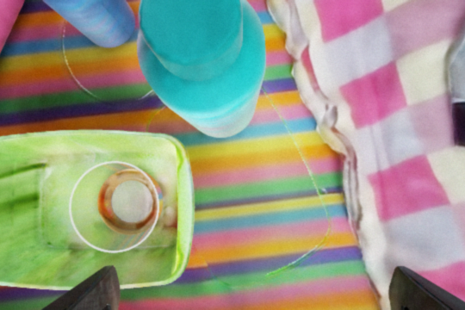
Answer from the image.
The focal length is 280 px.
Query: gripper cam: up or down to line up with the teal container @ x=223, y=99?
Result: Up in the wrist-cam view.
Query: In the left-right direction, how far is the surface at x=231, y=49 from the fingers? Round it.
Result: From here, 1 centimeter to the left.
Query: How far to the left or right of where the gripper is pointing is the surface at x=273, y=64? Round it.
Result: Close to 5 centimeters to the right.
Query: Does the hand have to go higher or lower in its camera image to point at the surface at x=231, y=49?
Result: Shift up.
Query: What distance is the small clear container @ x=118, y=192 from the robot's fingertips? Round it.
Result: It measures 34 centimeters.
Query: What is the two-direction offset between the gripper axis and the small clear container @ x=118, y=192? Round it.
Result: It's 17 centimeters to the left and 12 centimeters down.
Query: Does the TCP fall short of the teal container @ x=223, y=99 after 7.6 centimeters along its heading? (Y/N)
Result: Y.
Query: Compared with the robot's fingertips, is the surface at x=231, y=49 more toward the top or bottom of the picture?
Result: The surface at x=231, y=49 is closer to the top edge than the robot's fingertips.
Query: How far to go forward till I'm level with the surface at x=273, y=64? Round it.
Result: That'd be 35 centimeters.
